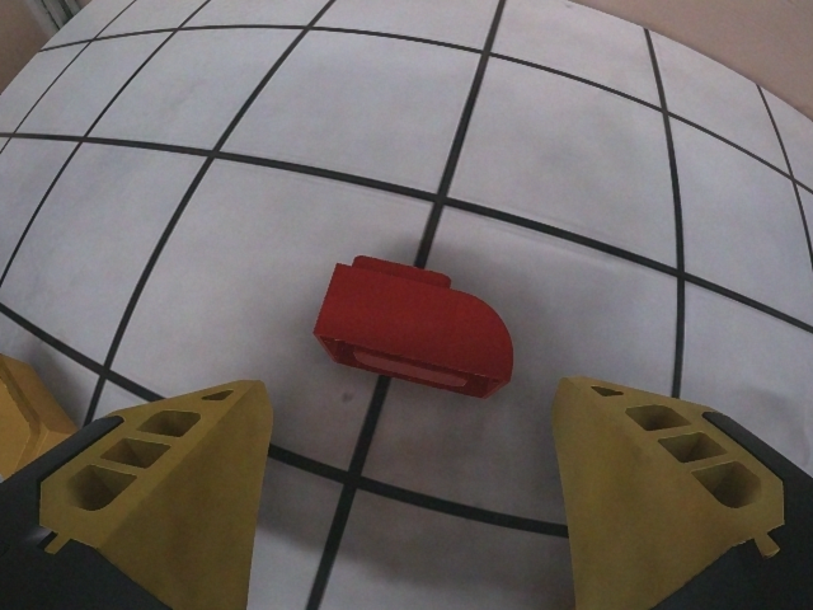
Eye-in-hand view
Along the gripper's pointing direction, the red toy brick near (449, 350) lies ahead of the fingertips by 0.5 cm.
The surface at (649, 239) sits 11.7 cm from the gripper's fingertips.
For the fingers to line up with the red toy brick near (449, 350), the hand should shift 0.9 cm to the right.
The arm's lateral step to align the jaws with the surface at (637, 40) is 14.6 cm to the right.
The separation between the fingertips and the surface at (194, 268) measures 9.5 cm.
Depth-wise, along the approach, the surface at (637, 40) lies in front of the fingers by 18.8 cm.
